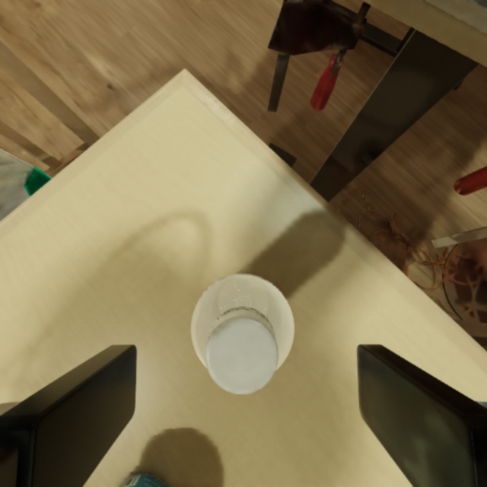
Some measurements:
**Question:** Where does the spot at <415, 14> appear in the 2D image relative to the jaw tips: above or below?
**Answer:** above

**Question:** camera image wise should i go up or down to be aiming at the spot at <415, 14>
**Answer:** up

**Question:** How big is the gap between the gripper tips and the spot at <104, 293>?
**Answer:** 11.3in

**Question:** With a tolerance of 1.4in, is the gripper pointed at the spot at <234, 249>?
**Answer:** no

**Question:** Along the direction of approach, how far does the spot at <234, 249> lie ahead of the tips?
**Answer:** 8.9in

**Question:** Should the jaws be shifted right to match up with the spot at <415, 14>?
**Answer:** yes

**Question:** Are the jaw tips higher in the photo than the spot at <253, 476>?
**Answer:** yes

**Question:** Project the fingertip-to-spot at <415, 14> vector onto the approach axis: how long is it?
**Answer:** 4.3in

